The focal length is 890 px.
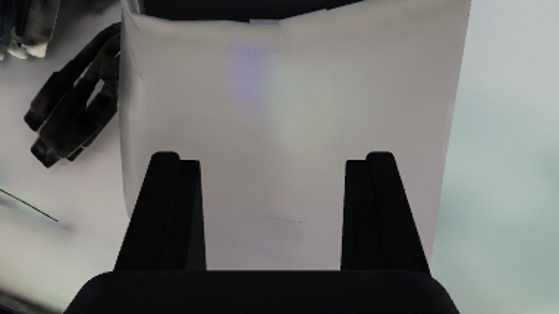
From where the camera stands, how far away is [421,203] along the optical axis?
0.737ft

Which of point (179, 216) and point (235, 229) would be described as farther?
point (235, 229)

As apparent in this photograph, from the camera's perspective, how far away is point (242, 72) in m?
0.18

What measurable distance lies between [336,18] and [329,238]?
0.206ft

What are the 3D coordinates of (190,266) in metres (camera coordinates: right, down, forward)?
(-0.012, 0.014, 0.118)

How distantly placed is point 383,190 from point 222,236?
4.10 inches

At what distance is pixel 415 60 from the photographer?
0.604ft

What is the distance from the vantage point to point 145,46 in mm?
186

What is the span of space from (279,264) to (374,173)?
0.10 meters

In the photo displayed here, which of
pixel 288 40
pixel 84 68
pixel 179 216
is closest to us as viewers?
pixel 179 216

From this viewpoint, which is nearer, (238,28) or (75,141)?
(238,28)

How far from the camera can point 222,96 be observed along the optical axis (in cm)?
18.8

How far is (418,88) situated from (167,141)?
5.7cm

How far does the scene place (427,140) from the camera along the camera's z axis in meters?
0.21

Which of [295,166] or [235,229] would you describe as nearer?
[295,166]

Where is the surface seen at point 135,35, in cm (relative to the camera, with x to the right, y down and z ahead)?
(-3.0, -2.5, 18.6)

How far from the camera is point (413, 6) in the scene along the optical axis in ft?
0.56

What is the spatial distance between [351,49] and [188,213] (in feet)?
0.23

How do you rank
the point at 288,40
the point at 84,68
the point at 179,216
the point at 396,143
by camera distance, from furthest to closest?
the point at 84,68 > the point at 396,143 > the point at 288,40 > the point at 179,216

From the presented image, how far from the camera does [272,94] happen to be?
0.607ft

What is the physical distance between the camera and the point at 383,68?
0.18m

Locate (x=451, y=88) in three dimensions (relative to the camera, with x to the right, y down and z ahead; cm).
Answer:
(3.8, -1.5, 19.8)
